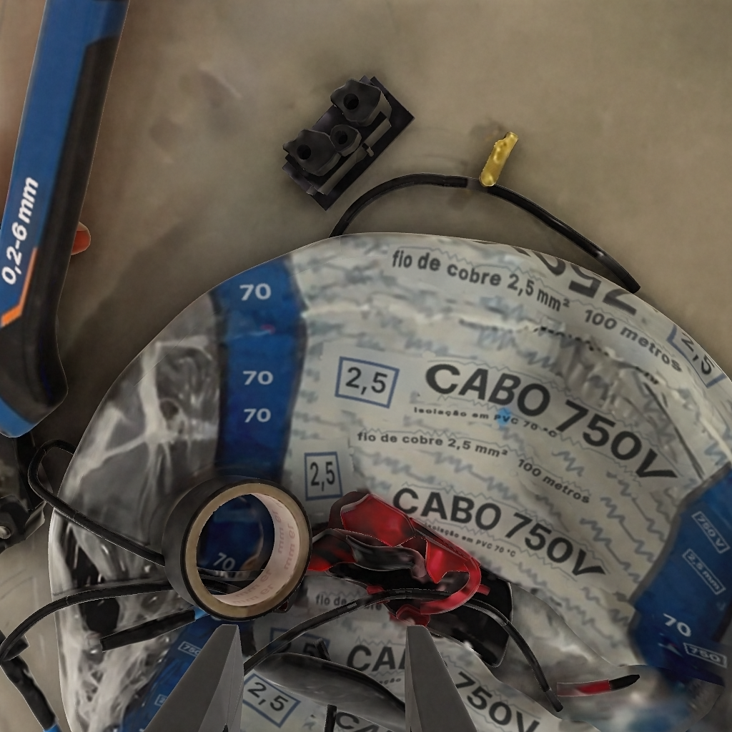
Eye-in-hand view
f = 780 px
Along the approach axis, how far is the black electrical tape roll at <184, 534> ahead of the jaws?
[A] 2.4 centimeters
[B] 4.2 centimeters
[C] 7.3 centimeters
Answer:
C
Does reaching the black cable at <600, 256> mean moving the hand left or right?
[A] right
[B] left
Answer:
A
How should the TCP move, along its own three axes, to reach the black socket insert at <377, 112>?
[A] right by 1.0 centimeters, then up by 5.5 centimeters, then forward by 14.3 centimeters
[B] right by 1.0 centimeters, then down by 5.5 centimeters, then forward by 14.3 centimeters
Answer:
A
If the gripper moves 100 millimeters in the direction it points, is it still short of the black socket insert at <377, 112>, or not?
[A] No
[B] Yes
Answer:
B
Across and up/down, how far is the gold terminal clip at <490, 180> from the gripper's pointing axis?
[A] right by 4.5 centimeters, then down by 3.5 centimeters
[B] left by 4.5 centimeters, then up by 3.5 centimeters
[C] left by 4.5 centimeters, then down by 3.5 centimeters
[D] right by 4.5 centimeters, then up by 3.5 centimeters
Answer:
D
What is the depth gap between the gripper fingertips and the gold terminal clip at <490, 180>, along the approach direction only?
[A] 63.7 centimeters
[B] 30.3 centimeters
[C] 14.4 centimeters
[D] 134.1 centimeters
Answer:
C
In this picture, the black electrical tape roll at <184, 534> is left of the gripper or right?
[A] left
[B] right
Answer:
A
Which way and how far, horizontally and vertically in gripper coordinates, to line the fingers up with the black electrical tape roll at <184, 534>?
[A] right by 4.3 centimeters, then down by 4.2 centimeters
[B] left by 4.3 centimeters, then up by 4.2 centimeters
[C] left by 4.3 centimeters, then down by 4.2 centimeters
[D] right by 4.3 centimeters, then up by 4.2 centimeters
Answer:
C
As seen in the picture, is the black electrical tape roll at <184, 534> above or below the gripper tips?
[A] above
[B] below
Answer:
A
